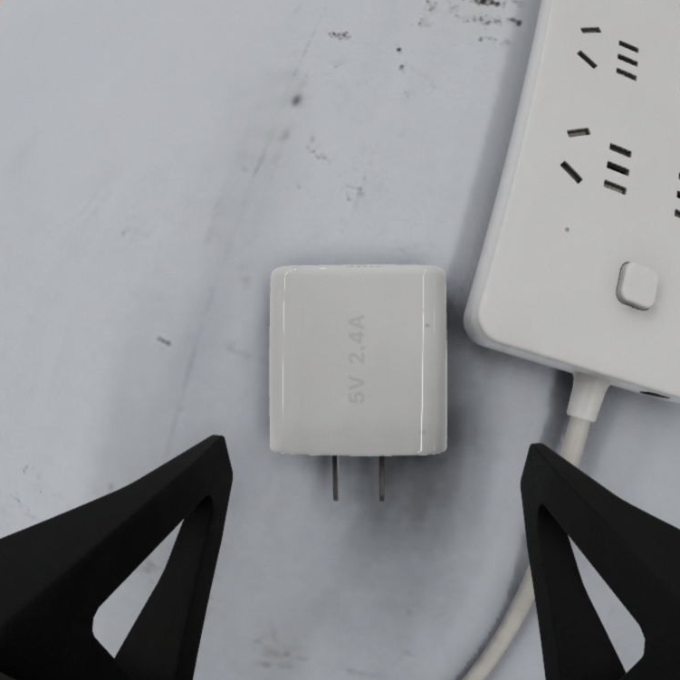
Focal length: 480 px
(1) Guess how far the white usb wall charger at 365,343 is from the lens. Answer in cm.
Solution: ~12.1 cm
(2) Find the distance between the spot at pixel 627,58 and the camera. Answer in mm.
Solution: ~116 mm
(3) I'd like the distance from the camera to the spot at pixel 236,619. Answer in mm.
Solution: ~152 mm
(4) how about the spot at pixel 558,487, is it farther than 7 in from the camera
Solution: No
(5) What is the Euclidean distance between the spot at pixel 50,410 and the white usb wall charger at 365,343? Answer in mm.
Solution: ~129 mm
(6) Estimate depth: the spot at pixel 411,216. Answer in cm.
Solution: ~14.9 cm
